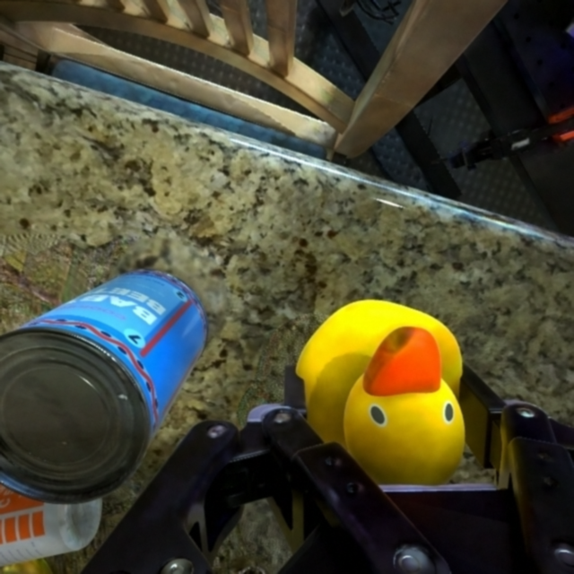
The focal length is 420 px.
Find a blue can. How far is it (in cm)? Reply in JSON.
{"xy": [78, 424], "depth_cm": 16.4}
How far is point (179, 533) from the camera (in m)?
0.080
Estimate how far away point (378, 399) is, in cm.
11.3
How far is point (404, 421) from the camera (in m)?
0.108
